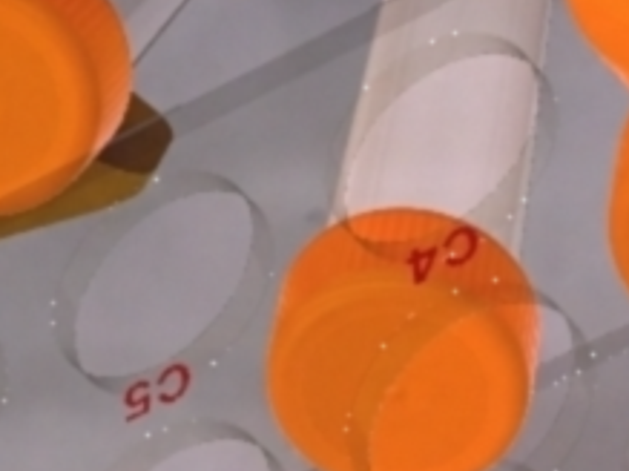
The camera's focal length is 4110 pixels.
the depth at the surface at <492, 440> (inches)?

12.6

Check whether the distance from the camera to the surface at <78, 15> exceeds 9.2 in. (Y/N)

Y.

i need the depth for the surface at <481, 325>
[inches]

12.4

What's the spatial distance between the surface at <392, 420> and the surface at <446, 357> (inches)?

0.3

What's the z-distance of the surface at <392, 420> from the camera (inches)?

12.6

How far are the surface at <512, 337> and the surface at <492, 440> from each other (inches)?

0.4

